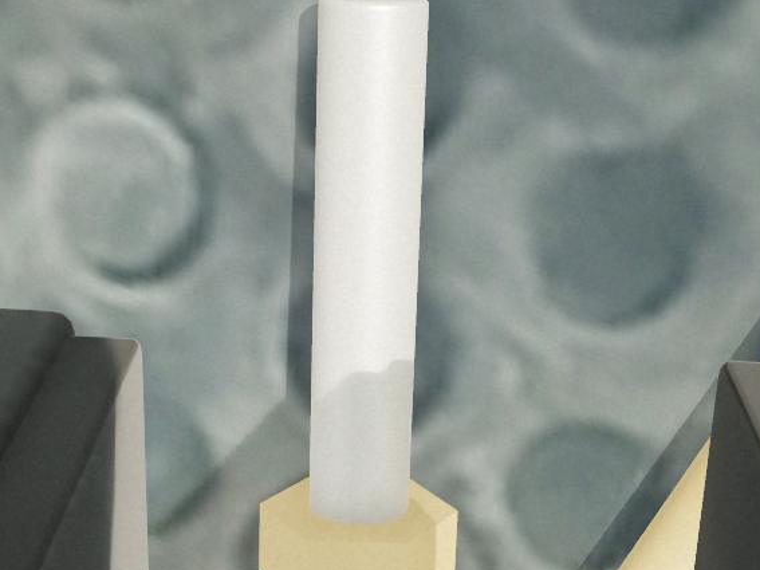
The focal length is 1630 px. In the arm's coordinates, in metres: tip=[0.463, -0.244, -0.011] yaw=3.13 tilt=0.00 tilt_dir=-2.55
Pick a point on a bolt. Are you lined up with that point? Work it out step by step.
Bolt: at (333, 517)
Going straight down, the gripper lands at: (419, 211)
Error right in the image ≈ -0.006 m
Error up in the image ≈ -0.022 m
Image right, in the arm's axes = (cos(yaw), sin(yaw)) = (cos(3.13), sin(3.13)) = (-1.000, 0.012)
Image up, in the arm's axes = (-sin(yaw), cos(yaw)) = (-0.012, -1.000)
Move = error right · image right + error up · image up = -0.006 · (-1.000, 0.012) + (-0.022) · (-0.012, -1.000) = (0.006, 0.022) m
Goal = tip + move = (0.463, -0.244) + (0.006, 0.022) = (0.469, -0.222) m
Length of the move = √(0.006² + 0.022²) = 0.023 m
Lined up (within 0.02 m)? 0.023 ≥ 0.02, so no
